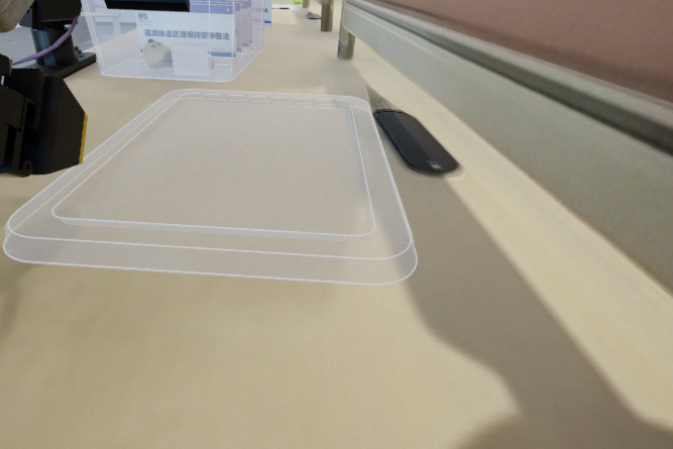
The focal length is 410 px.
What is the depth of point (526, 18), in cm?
25.7
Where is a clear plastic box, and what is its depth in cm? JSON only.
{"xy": [144, 15], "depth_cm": 66.1}
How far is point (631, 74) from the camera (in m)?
0.181
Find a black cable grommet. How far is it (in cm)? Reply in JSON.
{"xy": [414, 140], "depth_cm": 48.2}
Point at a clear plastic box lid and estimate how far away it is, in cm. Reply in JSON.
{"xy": [298, 155], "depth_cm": 41.6}
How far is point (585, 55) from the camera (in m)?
0.207
